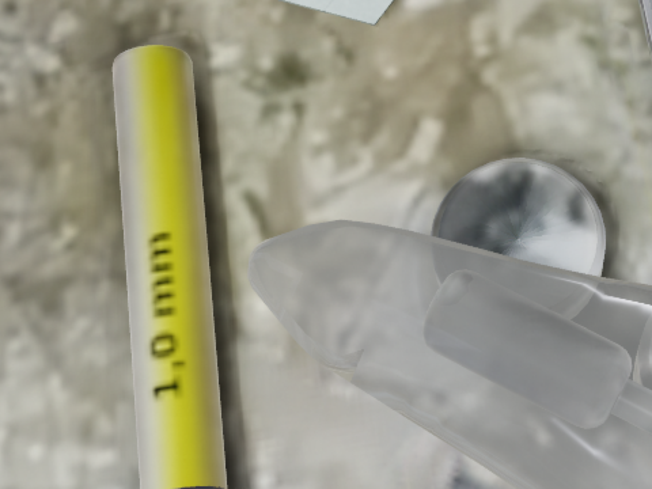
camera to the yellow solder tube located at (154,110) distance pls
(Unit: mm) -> 288mm
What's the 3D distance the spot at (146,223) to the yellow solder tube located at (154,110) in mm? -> 21mm
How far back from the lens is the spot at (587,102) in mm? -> 295mm
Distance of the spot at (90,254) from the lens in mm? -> 298mm
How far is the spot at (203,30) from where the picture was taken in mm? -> 308mm
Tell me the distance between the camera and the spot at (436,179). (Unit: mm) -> 294mm
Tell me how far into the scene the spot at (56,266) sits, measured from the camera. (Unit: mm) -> 299mm
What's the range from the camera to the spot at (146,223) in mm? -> 283mm
